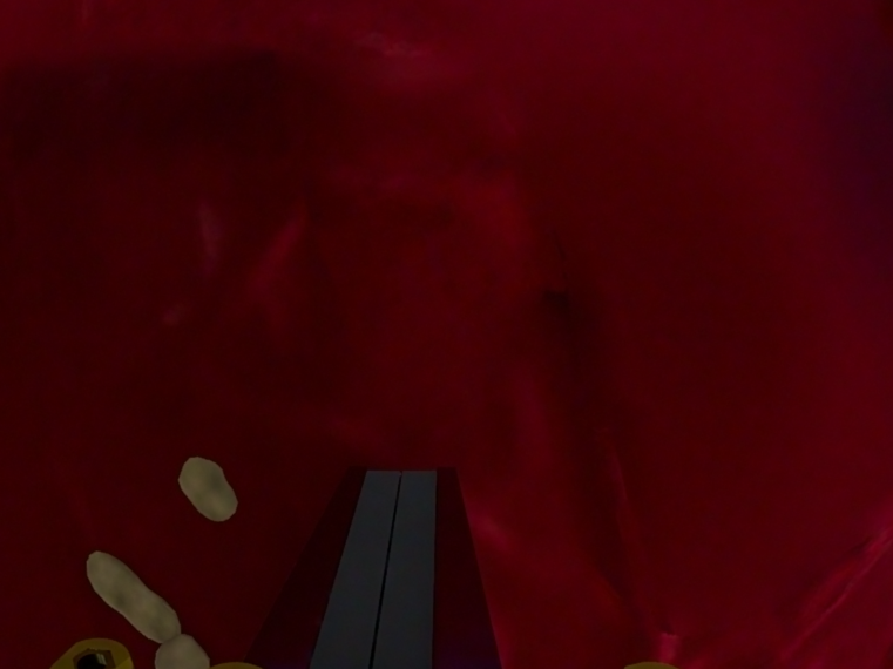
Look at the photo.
How far to go forward till I'm level with the spot at (177, 640)?
Answer:
38 mm
Sideways distance, fingertips to the spot at (166, 626)?
Answer:
93 mm to the left
What's the remaining forward stroke to the spot at (166, 626)?
Answer:
39 mm
